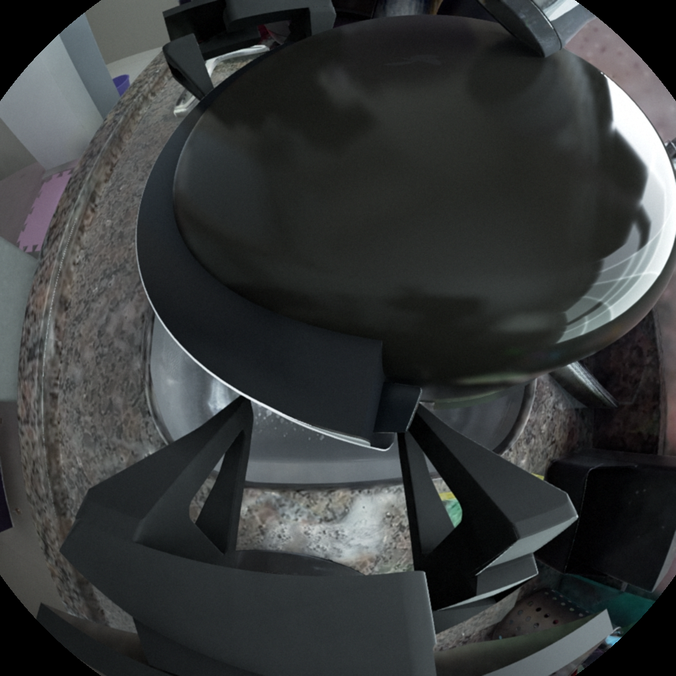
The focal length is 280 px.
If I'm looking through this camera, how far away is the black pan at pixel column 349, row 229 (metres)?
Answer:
0.053 metres
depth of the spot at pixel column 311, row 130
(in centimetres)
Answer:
6.6 centimetres
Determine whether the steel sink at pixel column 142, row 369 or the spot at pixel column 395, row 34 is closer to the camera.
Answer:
the spot at pixel column 395, row 34
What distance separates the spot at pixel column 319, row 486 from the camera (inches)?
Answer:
7.1 inches
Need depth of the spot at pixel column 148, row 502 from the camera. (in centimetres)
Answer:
4.1 centimetres
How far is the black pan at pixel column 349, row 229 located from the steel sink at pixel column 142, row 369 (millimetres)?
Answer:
194 millimetres
